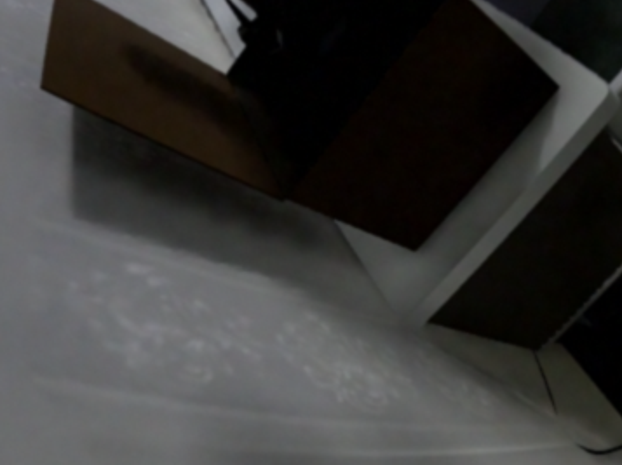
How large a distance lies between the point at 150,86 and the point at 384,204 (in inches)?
10.02

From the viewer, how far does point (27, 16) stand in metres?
0.674

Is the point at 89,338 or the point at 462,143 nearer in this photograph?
the point at 89,338

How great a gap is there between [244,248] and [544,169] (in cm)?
30.5

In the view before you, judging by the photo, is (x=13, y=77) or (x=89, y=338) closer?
(x=89, y=338)

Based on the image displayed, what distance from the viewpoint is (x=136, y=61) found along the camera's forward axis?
0.554 metres

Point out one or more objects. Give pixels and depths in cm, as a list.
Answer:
- brown cardboard box [358,171]: 55.0 cm

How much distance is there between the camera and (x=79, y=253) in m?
0.405

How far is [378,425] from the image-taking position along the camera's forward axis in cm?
46.3

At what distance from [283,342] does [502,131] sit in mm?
306

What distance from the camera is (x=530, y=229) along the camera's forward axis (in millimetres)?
637

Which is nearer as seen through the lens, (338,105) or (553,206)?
(553,206)

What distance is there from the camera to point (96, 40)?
1.719 feet

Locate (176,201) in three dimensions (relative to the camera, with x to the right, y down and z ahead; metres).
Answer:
(-0.128, -0.029, 0.558)

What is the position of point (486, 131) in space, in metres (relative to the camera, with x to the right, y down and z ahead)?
(0.175, -0.101, 0.572)

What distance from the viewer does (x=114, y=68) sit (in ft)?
1.654

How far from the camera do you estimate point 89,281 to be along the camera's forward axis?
1.280ft

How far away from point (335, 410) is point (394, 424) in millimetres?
63
